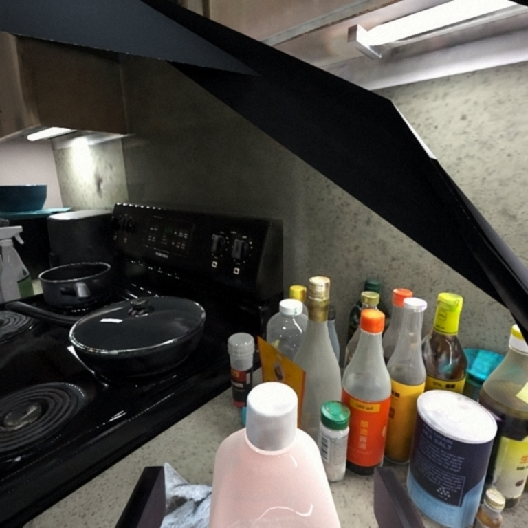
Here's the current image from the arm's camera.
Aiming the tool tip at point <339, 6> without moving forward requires 2.7 inches to the right and 12.6 inches up.
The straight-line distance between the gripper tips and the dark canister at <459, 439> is 13.1 inches.
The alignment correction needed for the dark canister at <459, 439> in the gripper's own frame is 8.8 inches to the right and 5.1 inches down.
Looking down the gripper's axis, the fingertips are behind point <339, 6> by 7.1 inches.
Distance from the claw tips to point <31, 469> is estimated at 17.4 inches.
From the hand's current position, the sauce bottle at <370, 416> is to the right.
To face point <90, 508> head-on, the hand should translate 9.3 inches to the left and 10.3 inches down.
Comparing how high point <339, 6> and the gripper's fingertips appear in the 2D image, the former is higher.
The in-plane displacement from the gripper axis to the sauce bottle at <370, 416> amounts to 5.7 inches to the right and 5.7 inches down.
